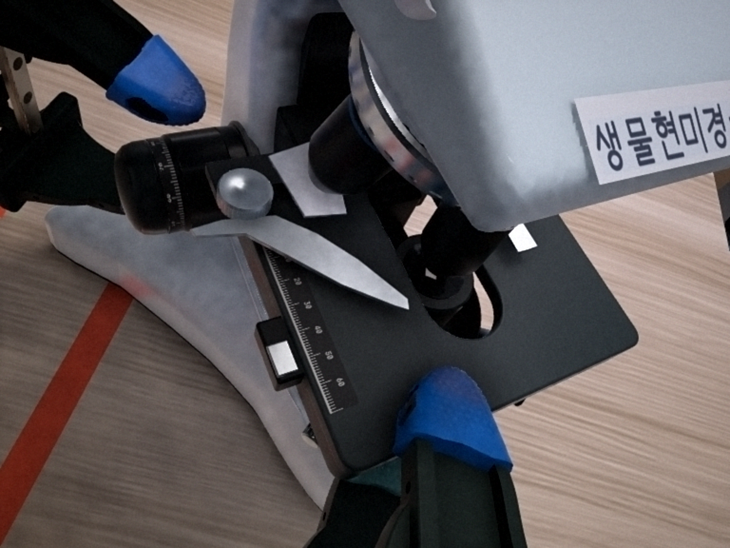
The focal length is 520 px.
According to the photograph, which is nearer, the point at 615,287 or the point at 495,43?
the point at 495,43

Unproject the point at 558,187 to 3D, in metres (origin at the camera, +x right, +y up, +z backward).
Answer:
(0.034, 0.015, -0.091)

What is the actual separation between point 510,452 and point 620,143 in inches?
11.87

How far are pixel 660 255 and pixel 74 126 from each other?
1.607 feet

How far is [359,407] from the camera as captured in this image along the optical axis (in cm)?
15.6

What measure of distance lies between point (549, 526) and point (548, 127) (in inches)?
12.69

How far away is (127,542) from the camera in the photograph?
27.1 centimetres

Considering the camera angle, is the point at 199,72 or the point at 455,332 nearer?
the point at 455,332

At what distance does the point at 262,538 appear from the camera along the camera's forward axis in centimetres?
28.9

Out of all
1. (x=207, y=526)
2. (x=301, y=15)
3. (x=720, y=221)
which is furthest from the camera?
(x=720, y=221)

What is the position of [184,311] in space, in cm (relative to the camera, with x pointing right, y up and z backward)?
(-10.5, -2.2, -30.1)

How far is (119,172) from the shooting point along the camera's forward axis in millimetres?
211

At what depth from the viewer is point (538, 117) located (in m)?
0.09

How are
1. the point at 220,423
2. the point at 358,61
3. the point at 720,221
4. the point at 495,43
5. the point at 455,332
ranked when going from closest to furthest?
1. the point at 495,43
2. the point at 358,61
3. the point at 455,332
4. the point at 220,423
5. the point at 720,221

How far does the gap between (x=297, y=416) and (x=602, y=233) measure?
35.6 centimetres

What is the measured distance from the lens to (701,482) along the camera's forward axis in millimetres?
382

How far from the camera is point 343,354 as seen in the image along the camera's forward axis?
16.3 cm

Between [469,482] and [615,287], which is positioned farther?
[615,287]

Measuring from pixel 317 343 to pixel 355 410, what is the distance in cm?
2.3

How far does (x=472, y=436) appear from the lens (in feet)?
0.46

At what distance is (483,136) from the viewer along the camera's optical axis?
0.283 ft

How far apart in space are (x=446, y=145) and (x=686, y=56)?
0.06 metres

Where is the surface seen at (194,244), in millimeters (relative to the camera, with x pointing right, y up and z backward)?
(-97, 16, -295)
